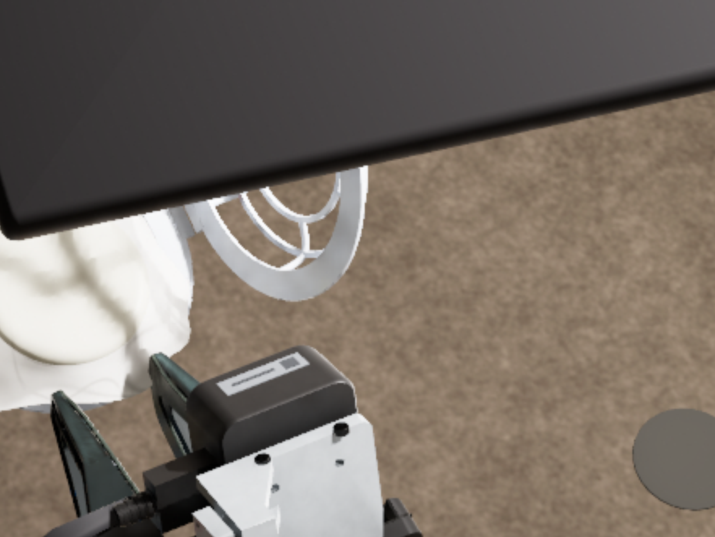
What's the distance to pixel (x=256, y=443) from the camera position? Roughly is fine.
roughly 1.0 meters

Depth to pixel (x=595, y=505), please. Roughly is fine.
roughly 3.0 meters

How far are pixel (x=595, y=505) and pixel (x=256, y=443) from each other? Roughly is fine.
roughly 2.0 meters

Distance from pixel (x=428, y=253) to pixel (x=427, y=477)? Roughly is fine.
roughly 0.2 meters

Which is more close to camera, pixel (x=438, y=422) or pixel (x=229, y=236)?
pixel (x=229, y=236)

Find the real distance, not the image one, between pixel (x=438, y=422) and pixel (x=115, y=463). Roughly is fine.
roughly 1.9 meters

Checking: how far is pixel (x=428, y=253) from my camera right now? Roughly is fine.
roughly 3.1 meters

